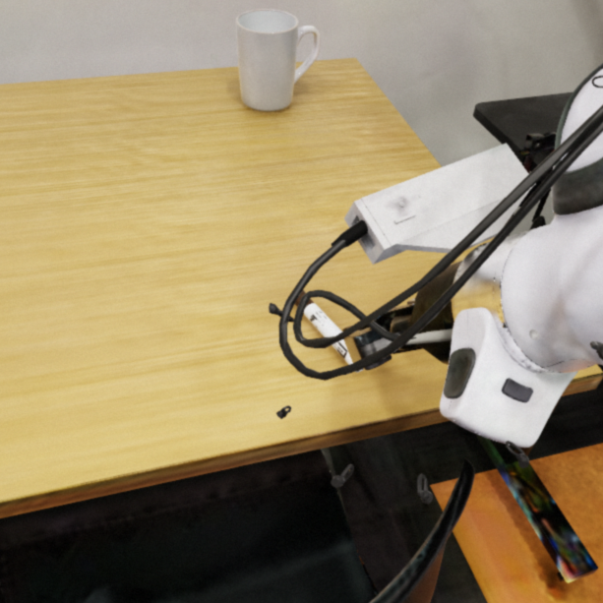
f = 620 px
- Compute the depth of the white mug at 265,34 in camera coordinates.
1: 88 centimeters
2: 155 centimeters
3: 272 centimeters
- 1
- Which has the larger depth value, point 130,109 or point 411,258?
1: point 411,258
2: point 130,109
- 2
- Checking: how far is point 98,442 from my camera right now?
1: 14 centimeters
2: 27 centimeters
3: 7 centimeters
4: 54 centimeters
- 4
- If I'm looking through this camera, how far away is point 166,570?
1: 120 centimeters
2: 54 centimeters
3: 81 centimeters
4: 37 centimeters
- 3
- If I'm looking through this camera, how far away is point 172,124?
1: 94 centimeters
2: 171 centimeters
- 1
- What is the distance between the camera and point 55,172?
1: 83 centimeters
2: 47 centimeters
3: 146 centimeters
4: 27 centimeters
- 1
